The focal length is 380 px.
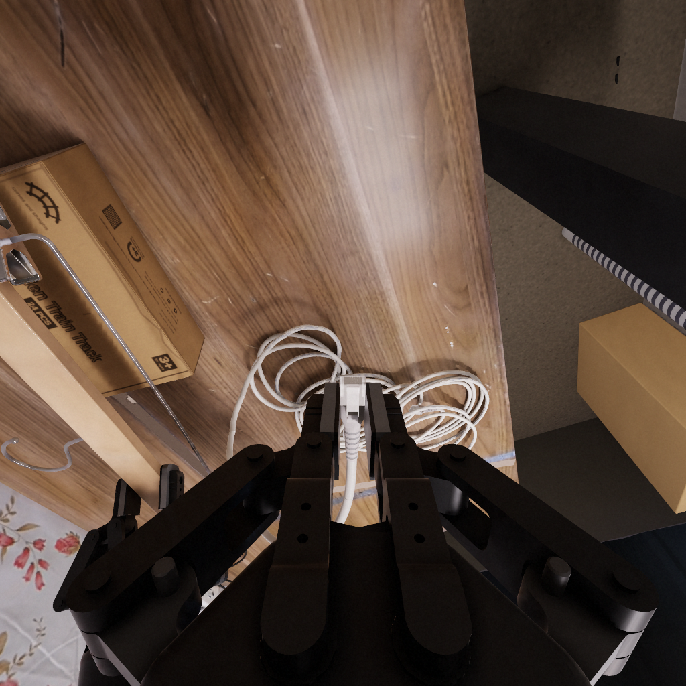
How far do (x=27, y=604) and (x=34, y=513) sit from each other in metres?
0.12

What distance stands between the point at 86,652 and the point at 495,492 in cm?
33.7

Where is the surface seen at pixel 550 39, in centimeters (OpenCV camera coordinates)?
(54.4, -79.8, 99.7)

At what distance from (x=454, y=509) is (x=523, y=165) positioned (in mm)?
856

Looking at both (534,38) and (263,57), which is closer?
(263,57)

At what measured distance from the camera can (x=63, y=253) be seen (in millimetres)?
290

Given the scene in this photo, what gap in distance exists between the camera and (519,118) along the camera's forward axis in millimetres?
818

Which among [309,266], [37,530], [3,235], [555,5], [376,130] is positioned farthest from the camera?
[555,5]

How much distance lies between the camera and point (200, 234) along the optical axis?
358 millimetres

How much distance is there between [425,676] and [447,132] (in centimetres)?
35.7

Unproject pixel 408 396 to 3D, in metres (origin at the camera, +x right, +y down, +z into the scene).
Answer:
(0.081, 0.066, 0.465)

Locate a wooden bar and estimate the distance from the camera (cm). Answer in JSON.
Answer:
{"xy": [104, 425], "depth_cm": 28.1}

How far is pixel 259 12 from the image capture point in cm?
26.5

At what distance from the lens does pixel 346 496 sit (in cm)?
18.9

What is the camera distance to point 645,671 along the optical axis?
4.316ft

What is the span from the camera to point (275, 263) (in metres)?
0.38

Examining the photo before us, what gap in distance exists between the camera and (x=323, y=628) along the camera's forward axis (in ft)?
0.22

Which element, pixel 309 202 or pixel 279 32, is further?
pixel 309 202

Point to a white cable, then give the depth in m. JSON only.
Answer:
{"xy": [352, 416], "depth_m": 0.160}
